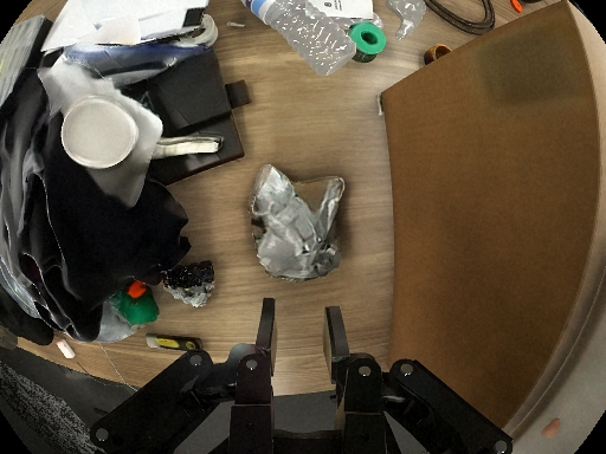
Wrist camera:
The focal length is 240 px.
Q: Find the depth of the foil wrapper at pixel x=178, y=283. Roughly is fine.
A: Close to 11 inches.
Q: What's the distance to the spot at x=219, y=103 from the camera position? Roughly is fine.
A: 10 inches, roughly.
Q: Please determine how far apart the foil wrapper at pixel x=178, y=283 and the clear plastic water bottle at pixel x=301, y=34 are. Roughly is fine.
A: Roughly 13 inches.
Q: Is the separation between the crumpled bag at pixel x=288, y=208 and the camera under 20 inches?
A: Yep.
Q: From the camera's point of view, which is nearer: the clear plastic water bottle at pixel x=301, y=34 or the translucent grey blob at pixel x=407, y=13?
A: The nearer one is the clear plastic water bottle.
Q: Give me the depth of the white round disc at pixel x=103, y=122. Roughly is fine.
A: Looks like 7 inches.
